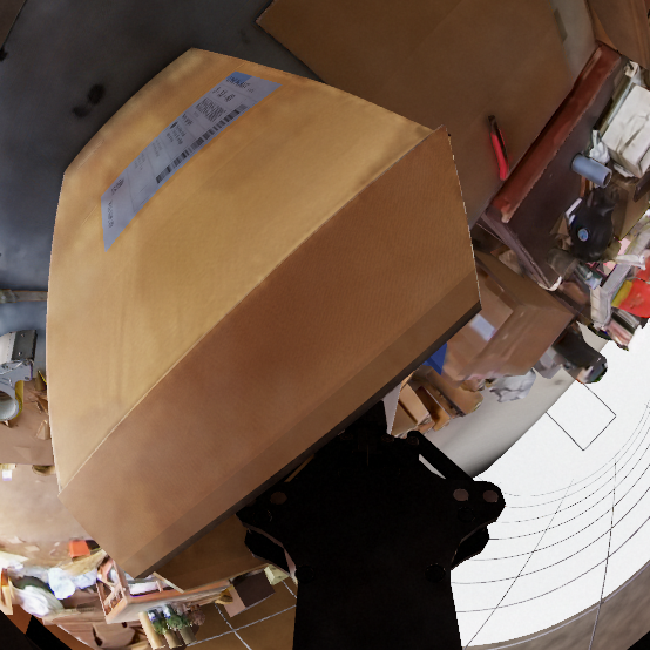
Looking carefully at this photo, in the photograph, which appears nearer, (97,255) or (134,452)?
(134,452)

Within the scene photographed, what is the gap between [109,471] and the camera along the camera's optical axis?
0.390ft

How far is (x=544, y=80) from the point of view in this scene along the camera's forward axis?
2.065 ft

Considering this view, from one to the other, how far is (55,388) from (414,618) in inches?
7.28

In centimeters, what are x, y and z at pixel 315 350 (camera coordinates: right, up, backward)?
(-0.3, -0.6, -9.8)

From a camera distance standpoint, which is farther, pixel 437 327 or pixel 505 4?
pixel 505 4

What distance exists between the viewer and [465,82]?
55.1 cm

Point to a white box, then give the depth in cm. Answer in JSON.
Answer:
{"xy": [631, 141], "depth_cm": 69.9}

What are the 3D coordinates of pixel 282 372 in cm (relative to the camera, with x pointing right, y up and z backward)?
(-1.1, -1.2, -10.0)

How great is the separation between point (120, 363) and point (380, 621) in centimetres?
12.8

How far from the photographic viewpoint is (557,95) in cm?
68.2

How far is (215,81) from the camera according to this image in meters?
0.229

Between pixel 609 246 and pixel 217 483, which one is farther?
pixel 609 246

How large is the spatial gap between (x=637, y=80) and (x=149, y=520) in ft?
4.321

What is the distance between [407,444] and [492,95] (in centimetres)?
72.1

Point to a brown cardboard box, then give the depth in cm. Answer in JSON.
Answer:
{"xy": [264, 338], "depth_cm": 10.8}

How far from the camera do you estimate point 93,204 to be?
23.4cm

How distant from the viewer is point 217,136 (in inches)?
6.88

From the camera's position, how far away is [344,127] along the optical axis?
134 millimetres
